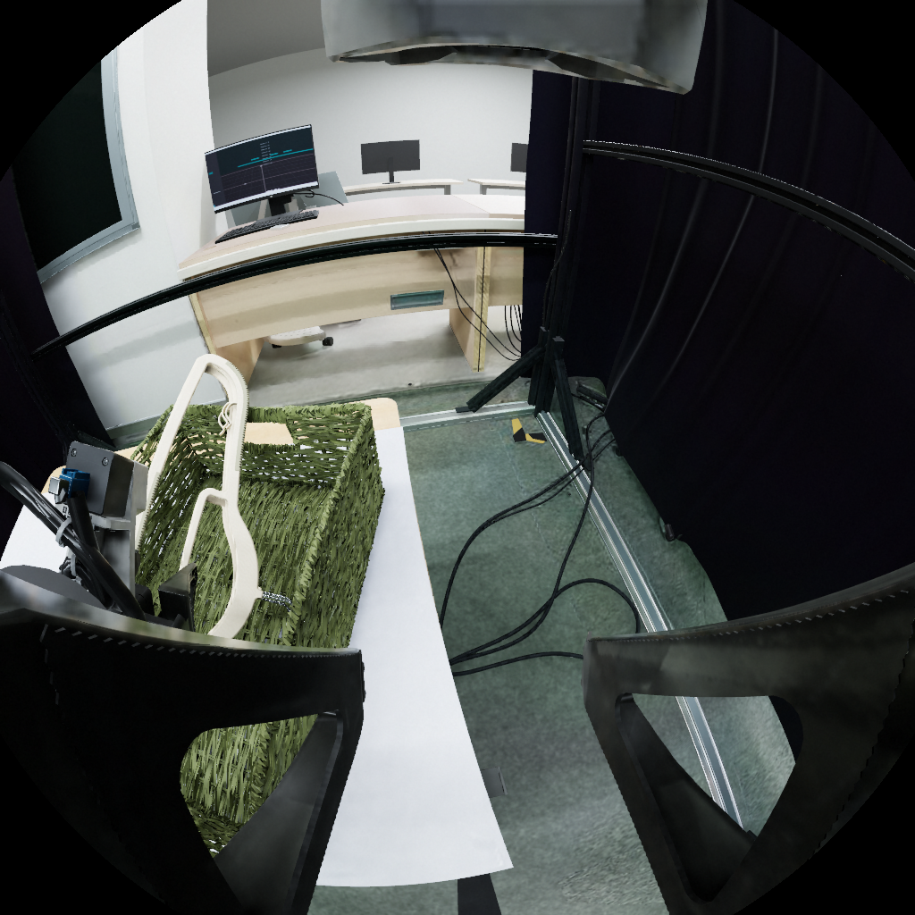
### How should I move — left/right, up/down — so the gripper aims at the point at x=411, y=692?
1.7 in to the left, 4.9 in down

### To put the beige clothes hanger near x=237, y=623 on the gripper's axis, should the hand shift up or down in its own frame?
down

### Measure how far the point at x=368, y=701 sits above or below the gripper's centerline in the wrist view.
5.2 in down

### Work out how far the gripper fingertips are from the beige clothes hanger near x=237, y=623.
10.8 in

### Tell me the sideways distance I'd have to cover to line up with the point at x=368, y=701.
3.1 in to the left

